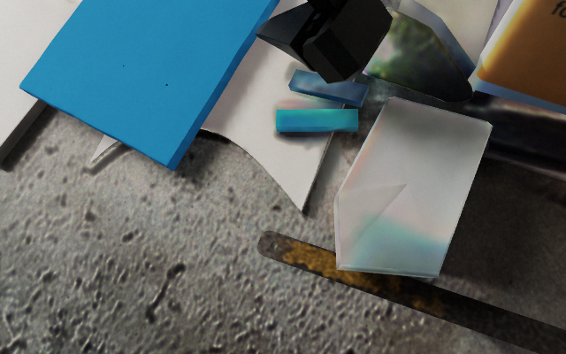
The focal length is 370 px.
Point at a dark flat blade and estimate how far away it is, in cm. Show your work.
Pixel: (485, 320)
Endpoints: (408, 307), (418, 280)
Span in the image = √((418 − 408)² + (307 − 280)²) = 29 px
Physical span ≈ 2.3 cm
Depth = focal length × physical span / span in the image = 370 × 2.3 / 29 = 29.3 cm
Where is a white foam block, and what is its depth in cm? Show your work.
Pixel: (416, 161)
Endpoints: (373, 273), (434, 107)
Span in the image = √((434 − 373)² + (273 − 107)²) = 177 px
Physical span ≈ 13.1 cm
Depth = focal length × physical span / span in the image = 370 × 13.1 / 177 = 27.4 cm
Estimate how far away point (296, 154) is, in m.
0.335
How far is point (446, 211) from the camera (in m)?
0.257
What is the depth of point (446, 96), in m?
0.305
